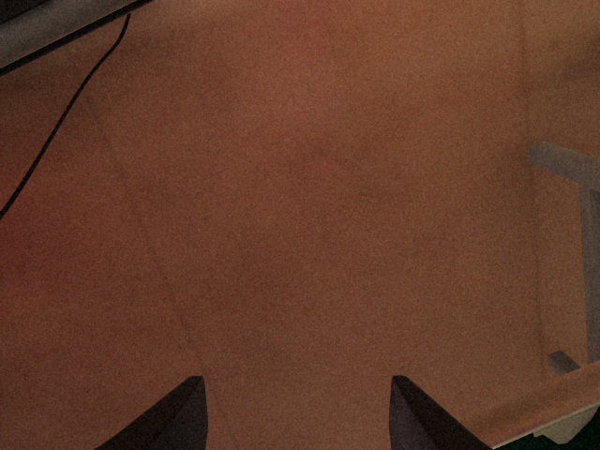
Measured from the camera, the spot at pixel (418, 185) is 1.04 metres away.
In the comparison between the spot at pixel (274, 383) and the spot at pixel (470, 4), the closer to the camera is the spot at pixel (470, 4).
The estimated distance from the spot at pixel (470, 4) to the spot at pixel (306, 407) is 0.92 metres.
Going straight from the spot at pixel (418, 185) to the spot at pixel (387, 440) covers 0.68 metres.
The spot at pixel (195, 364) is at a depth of 1.08 metres.
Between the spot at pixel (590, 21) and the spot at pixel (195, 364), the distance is 1.06 metres.
